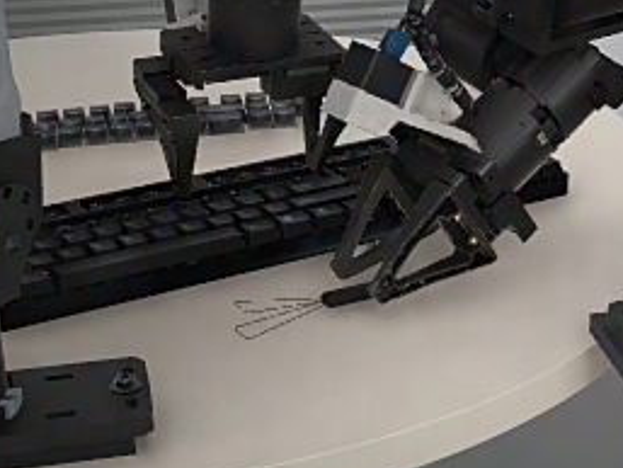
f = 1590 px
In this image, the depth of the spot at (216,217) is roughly 1032 millimetres.
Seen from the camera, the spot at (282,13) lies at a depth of 977 millimetres.
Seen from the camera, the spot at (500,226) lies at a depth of 939 millimetres.
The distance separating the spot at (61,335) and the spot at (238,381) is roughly 123 millimetres.
